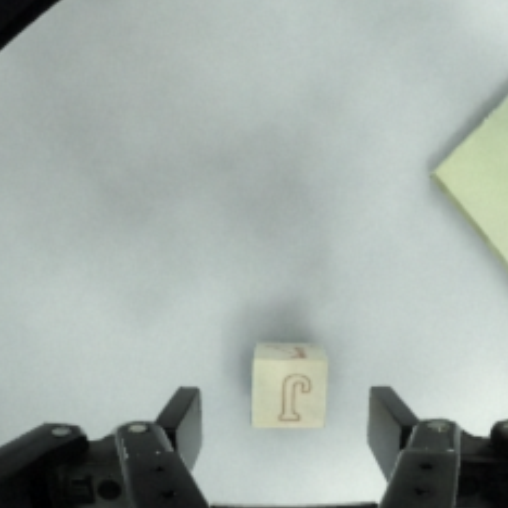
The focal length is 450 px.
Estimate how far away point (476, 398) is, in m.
0.20
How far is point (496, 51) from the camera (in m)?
0.20
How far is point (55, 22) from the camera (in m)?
0.20
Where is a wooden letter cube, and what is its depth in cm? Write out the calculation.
Location: (294, 402)
Endpoints: (251, 385), (327, 385)
Apparent size = 327 − 251 = 76 px
Real size ≈ 3.0 cm
Distance from the camera = focal length × real size / apparent size = 450 × 3.0 / 76 = 17.8 cm
